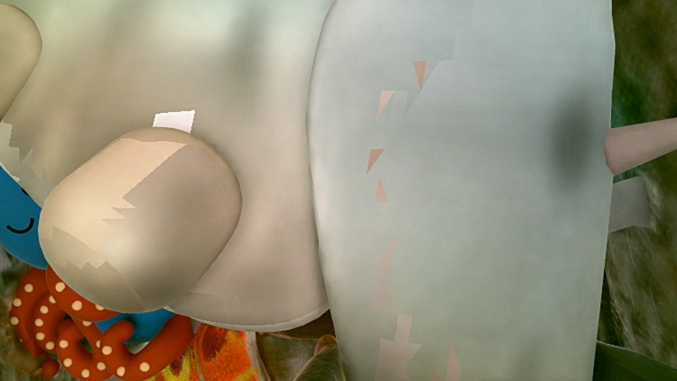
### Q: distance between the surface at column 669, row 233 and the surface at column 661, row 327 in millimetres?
59

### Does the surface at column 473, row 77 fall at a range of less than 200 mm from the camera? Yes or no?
yes

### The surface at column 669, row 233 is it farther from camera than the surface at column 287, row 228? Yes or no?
yes

